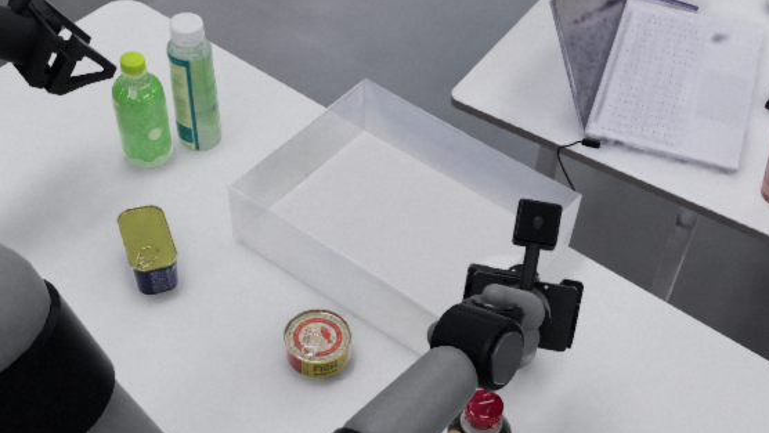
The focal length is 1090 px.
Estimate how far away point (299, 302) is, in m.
1.289
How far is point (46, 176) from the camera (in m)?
1.389
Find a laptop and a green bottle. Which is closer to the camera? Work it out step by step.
Laptop: at (645, 90), depth ≈ 171.0 cm
Green bottle: at (139, 123), depth ≈ 134.1 cm
Comparison: 134.1 < 171.0
Closer to the camera: green bottle
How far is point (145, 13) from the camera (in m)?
1.602
